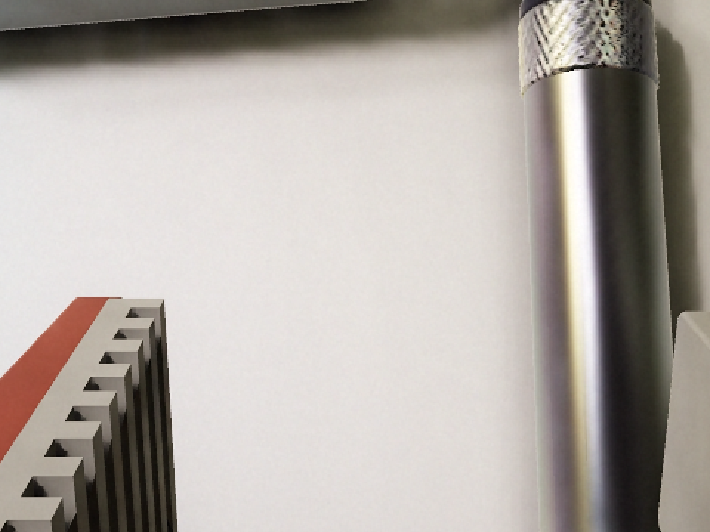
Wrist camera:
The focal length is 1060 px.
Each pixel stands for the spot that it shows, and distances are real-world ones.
The distance from the point at (629, 55) to the point at (201, 478) is 8.3 cm.
From the lens, the point at (629, 55) is about 14.2 cm away.
In camera coordinates, the point at (678, 22) has a depth of 16.4 cm.
